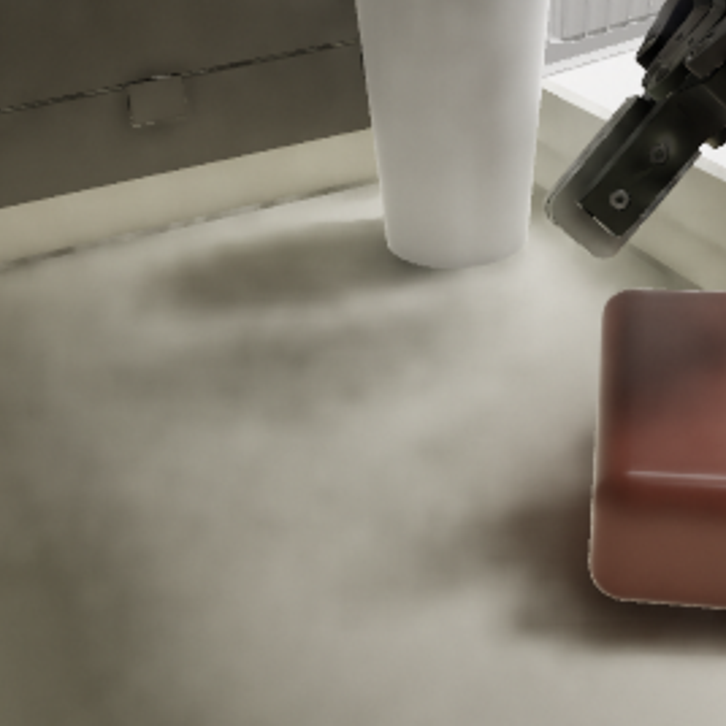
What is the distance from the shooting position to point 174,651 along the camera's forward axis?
277 mm

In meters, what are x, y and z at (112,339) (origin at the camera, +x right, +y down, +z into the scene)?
(-0.085, -0.008, 0.407)

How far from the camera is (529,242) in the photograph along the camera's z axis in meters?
0.453

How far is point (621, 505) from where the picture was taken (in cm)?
26.5

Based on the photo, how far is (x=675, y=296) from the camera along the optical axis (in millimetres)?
334

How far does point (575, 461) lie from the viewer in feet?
1.092

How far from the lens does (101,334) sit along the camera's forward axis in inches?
16.16

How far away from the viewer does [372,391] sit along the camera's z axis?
37.0 cm

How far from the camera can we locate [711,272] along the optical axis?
1.327 ft

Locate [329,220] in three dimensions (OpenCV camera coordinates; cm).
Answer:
(-1.4, -5.6, 48.1)

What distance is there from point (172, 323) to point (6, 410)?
68 millimetres

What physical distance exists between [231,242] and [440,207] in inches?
3.55
